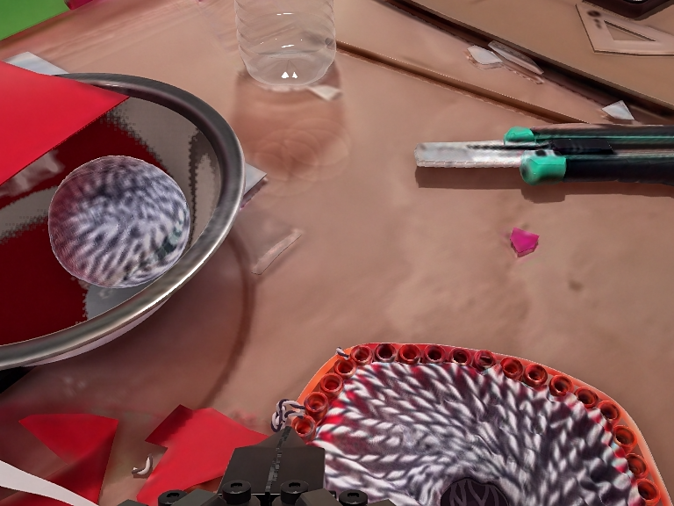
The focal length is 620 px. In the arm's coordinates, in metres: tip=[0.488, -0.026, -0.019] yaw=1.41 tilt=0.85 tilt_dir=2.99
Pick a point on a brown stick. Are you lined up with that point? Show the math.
Brown stick: pixel (365, 53)
Spot straight below the gripper: (293, 455)
Gap right in the image ≈ 0.034 m
Gap up in the image ≈ 0.274 m
Image right, in the arm's axes = (cos(yaw), sin(yaw)) = (cos(1.41), sin(1.41)) = (0.160, 0.987)
Image up, in the arm's axes = (-sin(yaw), cos(yaw)) = (-0.987, 0.160)
Move = gap right * image right + gap up * image up = 0.034 * (0.160, 0.987) + 0.274 * (-0.987, 0.160) = (-0.265, 0.077) m
Goal = tip + move = (0.488, -0.026) + (-0.265, 0.077) = (0.223, 0.051) m
Distance to move = sqrt((-0.265)^2 + 0.077^2) = 0.276 m
Lined up (within 0.02 m)? 0.276 >= 0.02, so no
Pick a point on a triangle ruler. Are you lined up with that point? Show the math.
Triangle ruler: pixel (599, 39)
Spot straight below the gripper: (293, 455)
Gap right in the image ≈ 0.183 m
Gap up in the image ≈ 0.273 m
Image right, in the arm's axes = (cos(yaw), sin(yaw)) = (cos(1.41), sin(1.41)) = (0.160, 0.987)
Image up, in the arm's axes = (-sin(yaw), cos(yaw)) = (-0.987, 0.160)
Move = gap right * image right + gap up * image up = 0.183 * (0.160, 0.987) + 0.273 * (-0.987, 0.160) = (-0.240, 0.224) m
Goal = tip + move = (0.488, -0.026) + (-0.240, 0.224) = (0.248, 0.198) m
Distance to move = sqrt((-0.240)^2 + 0.224^2) = 0.328 m
Lined up (within 0.02 m)? 0.328 >= 0.02, so no
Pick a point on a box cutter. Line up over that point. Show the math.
Box cutter: pixel (532, 154)
Spot straight below the gripper: (293, 455)
Gap right in the image ≈ 0.112 m
Gap up in the image ≈ 0.150 m
Image right, in the arm's axes = (cos(yaw), sin(yaw)) = (cos(1.41), sin(1.41)) = (0.160, 0.987)
Image up, in the arm's axes = (-sin(yaw), cos(yaw)) = (-0.987, 0.160)
Move = gap right * image right + gap up * image up = 0.112 * (0.160, 0.987) + 0.150 * (-0.987, 0.160) = (-0.130, 0.135) m
Goal = tip + move = (0.488, -0.026) + (-0.130, 0.135) = (0.358, 0.109) m
Distance to move = sqrt((-0.130)^2 + 0.135^2) = 0.187 m
Already lined up (within 0.02 m)? 0.187 >= 0.02, so no
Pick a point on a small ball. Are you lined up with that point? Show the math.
Small ball: pixel (118, 234)
Spot straight below the gripper: (293, 455)
Gap right in the image ≈ -0.064 m
Gap up in the image ≈ 0.064 m
Image right, in the arm's axes = (cos(yaw), sin(yaw)) = (cos(1.41), sin(1.41)) = (0.160, 0.987)
Image up, in the arm's axes = (-sin(yaw), cos(yaw)) = (-0.987, 0.160)
Move = gap right * image right + gap up * image up = -0.064 * (0.160, 0.987) + 0.064 * (-0.987, 0.160) = (-0.073, -0.053) m
Goal = tip + move = (0.488, -0.026) + (-0.073, -0.053) = (0.415, -0.079) m
Distance to move = sqrt((-0.073)^2 + (-0.053)^2) = 0.090 m
Lined up (within 0.02 m)? 0.090 >= 0.02, so no
